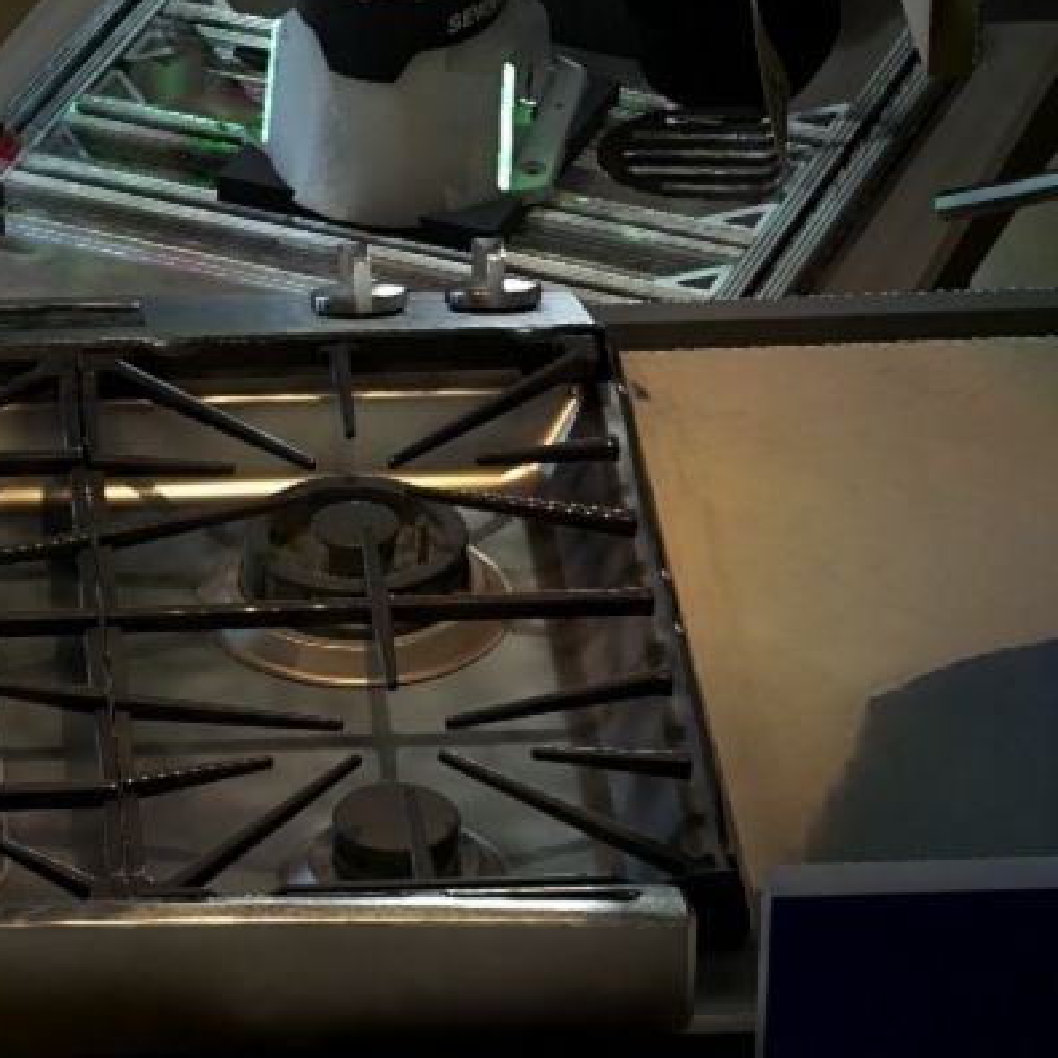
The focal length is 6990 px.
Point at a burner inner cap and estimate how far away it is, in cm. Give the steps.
Position in the image: (344, 523)
Edges: (311, 526), (401, 526)
Span in the image = 401 − 311 = 90 px
Actual span ≈ 4.5 cm
Distance from the camera = focal length × actual span ÷ span in the image = 6990 × 4.5 ÷ 90 = 349.5 cm
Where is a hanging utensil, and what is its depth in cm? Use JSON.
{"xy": [617, 135], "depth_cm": 301.0}
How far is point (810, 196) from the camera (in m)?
4.04
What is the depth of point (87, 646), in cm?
334.6
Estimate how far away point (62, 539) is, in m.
3.42
